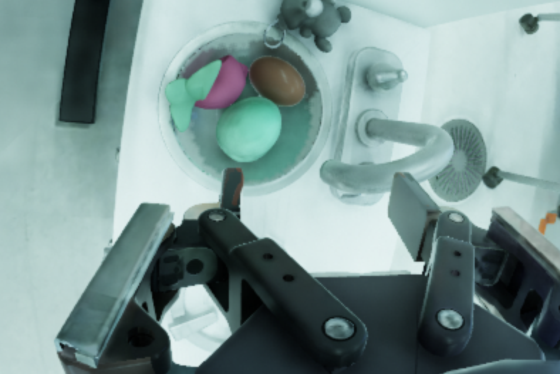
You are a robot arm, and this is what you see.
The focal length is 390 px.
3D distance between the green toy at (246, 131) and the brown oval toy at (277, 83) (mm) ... 56
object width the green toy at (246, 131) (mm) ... 67
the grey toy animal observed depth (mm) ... 326
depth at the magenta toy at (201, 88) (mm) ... 336
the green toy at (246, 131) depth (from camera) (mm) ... 351
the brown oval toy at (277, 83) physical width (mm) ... 41
